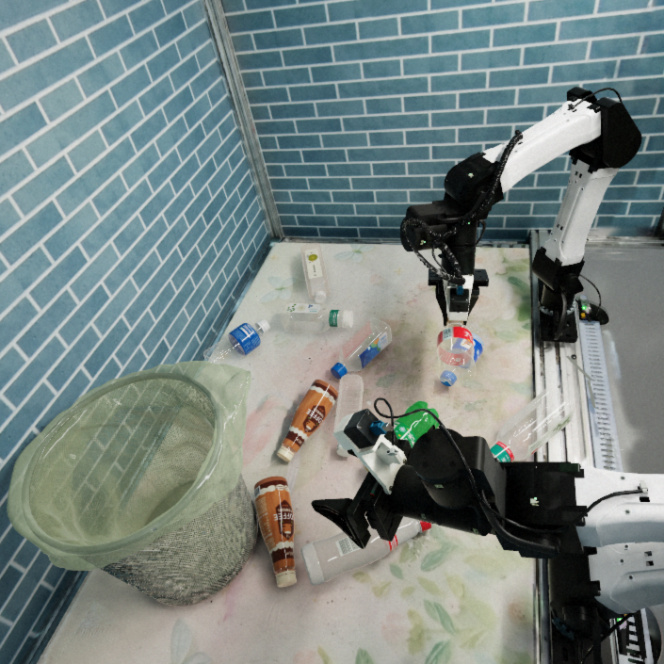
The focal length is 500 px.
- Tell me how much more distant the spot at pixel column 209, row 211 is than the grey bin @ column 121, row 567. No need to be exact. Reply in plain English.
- The spot at pixel column 209, row 211 is more remote from the camera than the grey bin @ column 121, row 567 by 0.55 m.
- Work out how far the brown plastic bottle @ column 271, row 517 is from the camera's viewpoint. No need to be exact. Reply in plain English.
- The camera sees the brown plastic bottle @ column 271, row 517 at a depth of 0.79 m.
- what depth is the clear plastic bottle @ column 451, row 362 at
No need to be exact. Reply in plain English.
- In this image, the depth of the clear plastic bottle @ column 451, row 362 is roughly 0.78 m.
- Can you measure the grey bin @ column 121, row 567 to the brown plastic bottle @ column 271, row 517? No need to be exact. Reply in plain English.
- The distance from the grey bin @ column 121, row 567 to the brown plastic bottle @ column 271, row 517 is 0.24 m.
